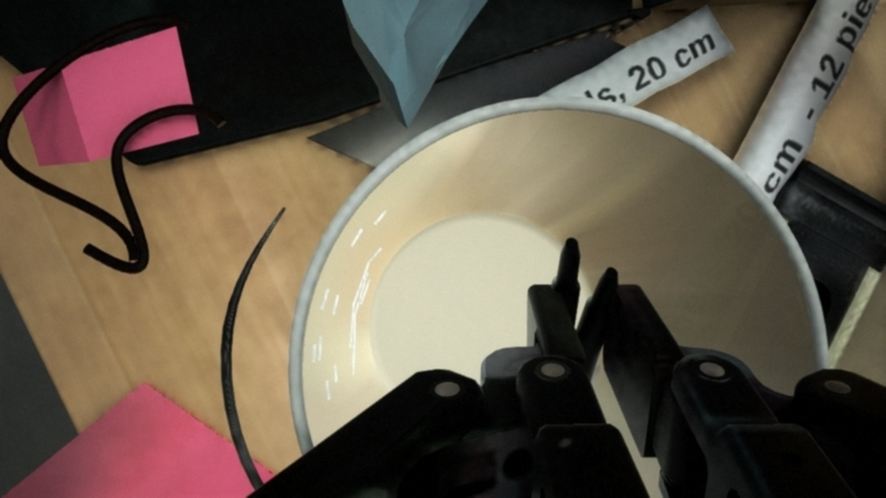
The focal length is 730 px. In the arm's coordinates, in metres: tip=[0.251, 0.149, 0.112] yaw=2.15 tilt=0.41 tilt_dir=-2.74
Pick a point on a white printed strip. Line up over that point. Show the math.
White printed strip: at (832, 45)
Where the gripper would land: (517, 307)
Gap right in the picture ≈ 0.105 m
Gap up in the picture ≈ 0.091 m
Picture right, in the arm's axes = (cos(yaw), sin(yaw)) = (cos(2.15), sin(2.15)) = (-0.547, 0.837)
Picture up, in the arm's axes = (-sin(yaw), cos(yaw)) = (-0.837, -0.547)
Move = gap right × picture right + gap up × picture up = 0.105 × (-0.547, 0.837) + 0.091 × (-0.837, -0.547) = (-0.134, 0.038) m
Goal = tip + move = (0.251, 0.149) + (-0.134, 0.038) = (0.117, 0.187) m
Distance to move = √((-0.134)² + 0.038²) = 0.139 m
Lined up before the move (within 0.02 m)? 0.139 ≥ 0.02, so no
